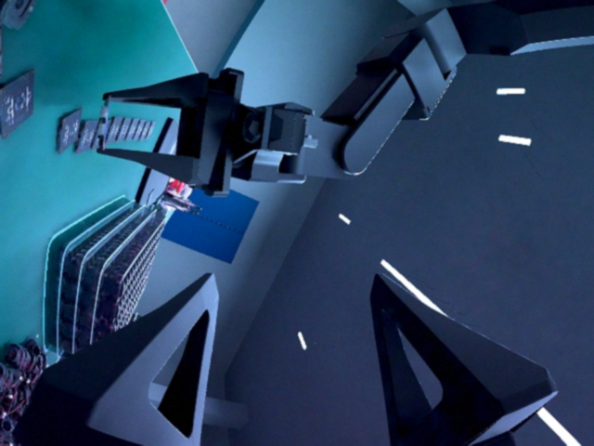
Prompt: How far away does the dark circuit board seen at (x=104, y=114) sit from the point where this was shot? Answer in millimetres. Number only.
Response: 147

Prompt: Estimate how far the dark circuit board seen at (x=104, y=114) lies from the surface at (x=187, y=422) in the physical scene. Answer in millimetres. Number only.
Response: 182

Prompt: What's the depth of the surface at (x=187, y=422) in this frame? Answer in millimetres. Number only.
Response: 73

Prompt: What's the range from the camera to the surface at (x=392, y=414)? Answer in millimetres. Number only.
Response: 78

